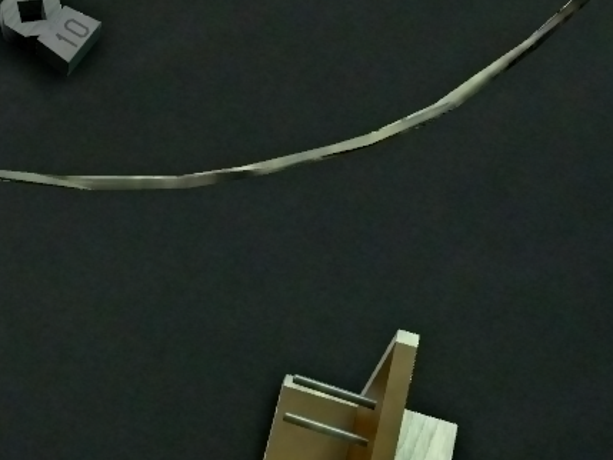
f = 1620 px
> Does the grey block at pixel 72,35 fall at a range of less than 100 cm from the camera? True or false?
true
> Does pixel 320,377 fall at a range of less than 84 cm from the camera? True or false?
true
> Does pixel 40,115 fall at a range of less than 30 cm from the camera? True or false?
false
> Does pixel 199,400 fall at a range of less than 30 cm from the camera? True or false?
false
